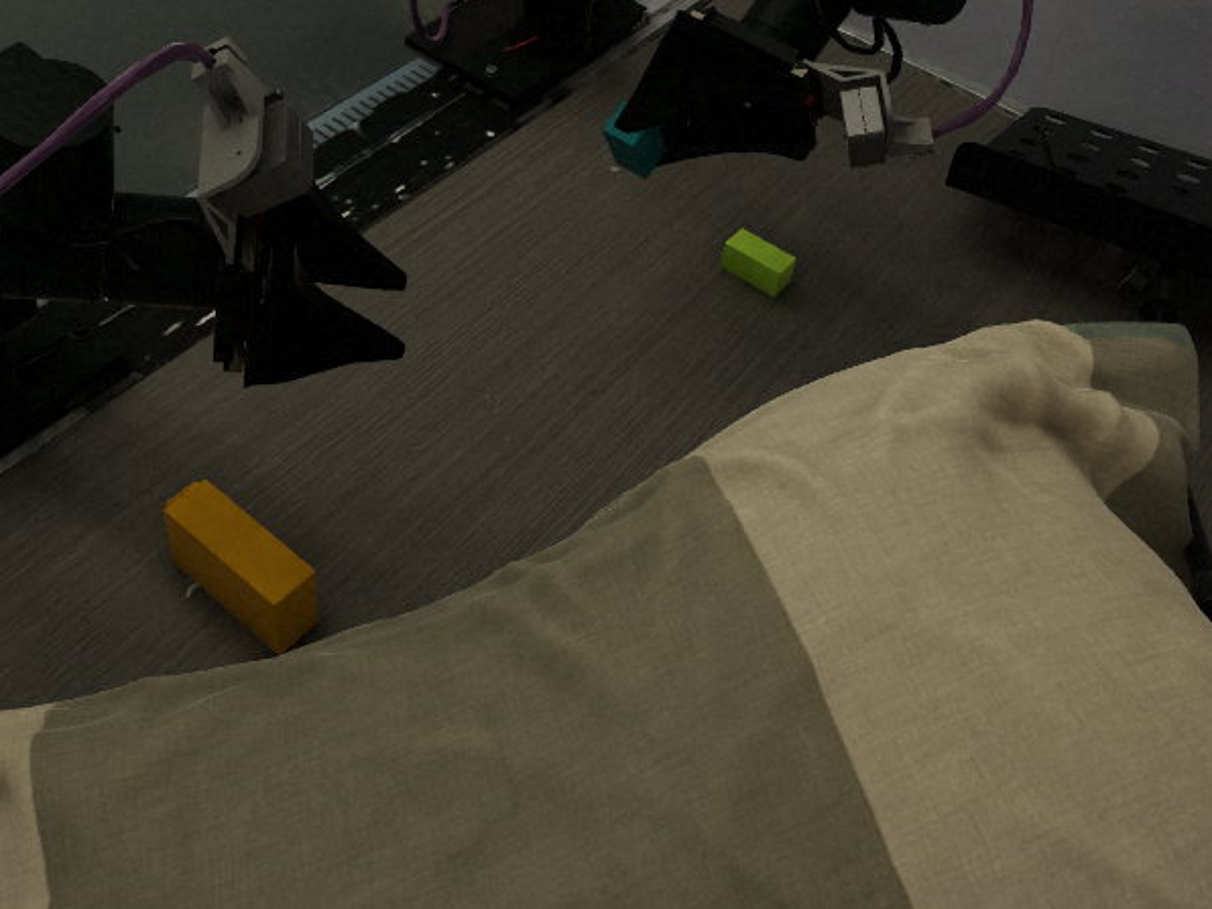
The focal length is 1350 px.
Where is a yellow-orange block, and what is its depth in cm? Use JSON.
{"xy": [255, 562], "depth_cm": 77.4}
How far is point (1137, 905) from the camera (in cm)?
50.7
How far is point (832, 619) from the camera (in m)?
0.56
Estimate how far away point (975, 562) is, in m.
0.57
